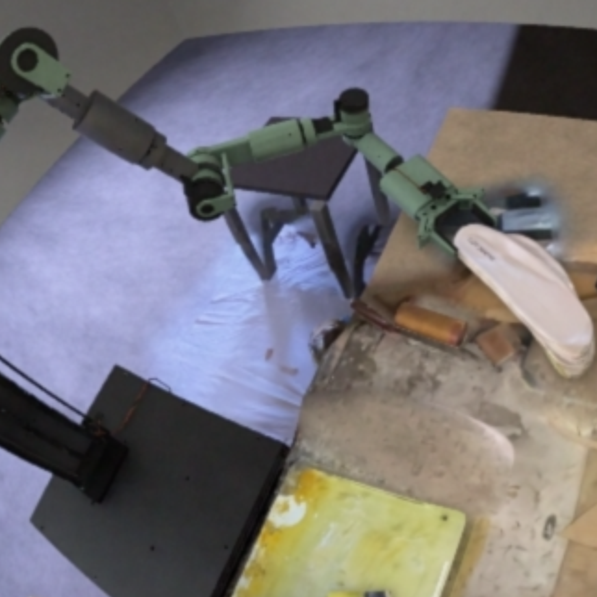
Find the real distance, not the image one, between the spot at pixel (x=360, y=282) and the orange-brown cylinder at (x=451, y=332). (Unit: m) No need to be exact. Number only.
1.0
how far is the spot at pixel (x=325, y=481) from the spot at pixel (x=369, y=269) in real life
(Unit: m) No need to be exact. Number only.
1.1
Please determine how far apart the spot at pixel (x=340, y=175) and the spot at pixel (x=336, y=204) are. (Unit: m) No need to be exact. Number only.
0.6
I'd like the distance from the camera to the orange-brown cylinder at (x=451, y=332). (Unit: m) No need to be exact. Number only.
0.7
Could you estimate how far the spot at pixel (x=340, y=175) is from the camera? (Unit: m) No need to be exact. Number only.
1.4
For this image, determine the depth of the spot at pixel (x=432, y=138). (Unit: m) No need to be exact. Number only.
2.0
